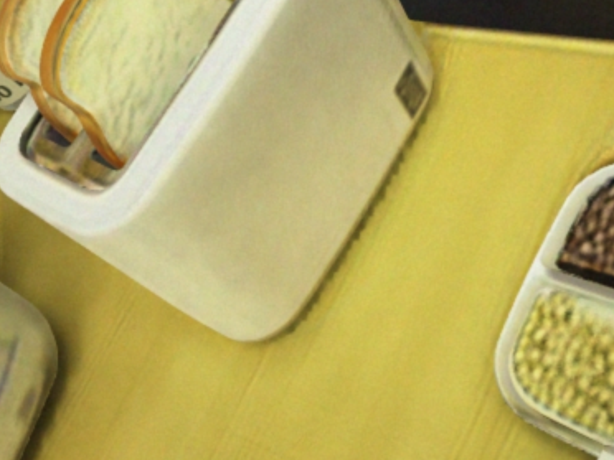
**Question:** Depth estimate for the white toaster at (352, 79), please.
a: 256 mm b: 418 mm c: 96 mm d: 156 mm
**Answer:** b: 418 mm

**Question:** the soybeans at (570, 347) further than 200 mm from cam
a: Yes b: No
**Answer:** a: Yes

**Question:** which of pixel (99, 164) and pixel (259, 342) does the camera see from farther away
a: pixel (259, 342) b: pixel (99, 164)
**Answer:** a: pixel (259, 342)

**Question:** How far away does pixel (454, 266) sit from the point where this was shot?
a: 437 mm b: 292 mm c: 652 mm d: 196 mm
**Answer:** a: 437 mm

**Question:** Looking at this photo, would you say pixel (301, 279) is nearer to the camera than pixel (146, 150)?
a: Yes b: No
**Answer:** b: No

